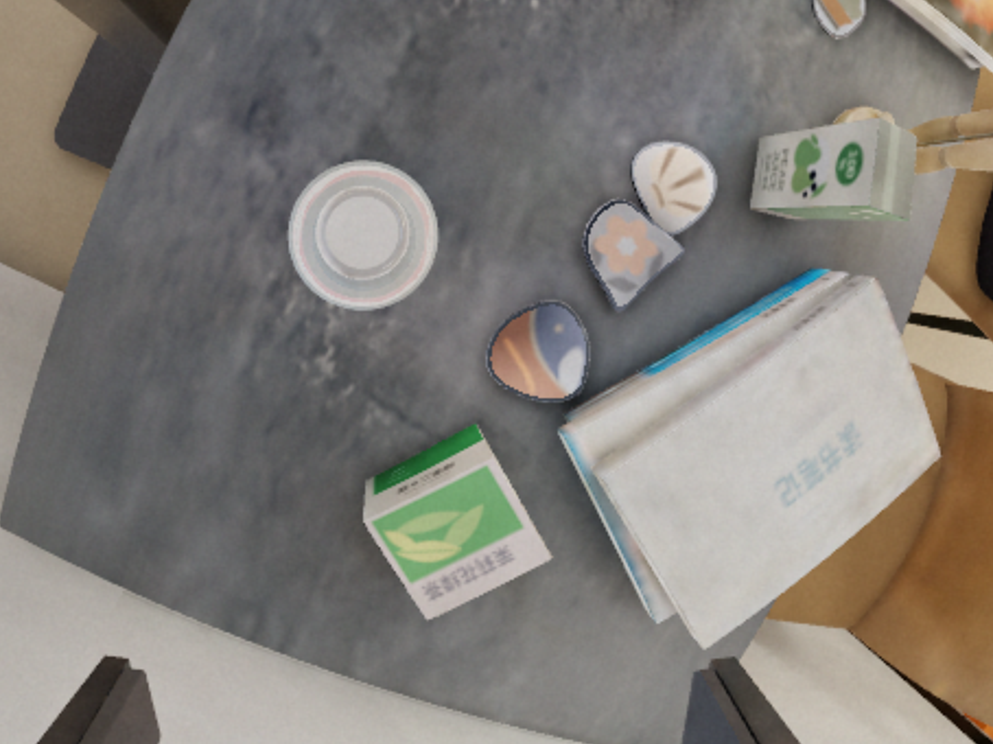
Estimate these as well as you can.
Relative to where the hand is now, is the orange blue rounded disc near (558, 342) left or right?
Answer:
right
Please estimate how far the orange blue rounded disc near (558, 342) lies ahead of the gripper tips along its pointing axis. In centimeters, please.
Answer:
about 36.9 cm
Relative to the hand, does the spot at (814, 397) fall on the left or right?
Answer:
right
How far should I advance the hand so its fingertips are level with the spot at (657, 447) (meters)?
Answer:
about 0.298 m
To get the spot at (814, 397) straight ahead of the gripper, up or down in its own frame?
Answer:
down
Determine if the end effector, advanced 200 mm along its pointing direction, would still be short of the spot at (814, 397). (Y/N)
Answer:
Y
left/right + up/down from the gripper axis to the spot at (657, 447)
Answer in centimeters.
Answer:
right 13.8 cm and down 6.4 cm
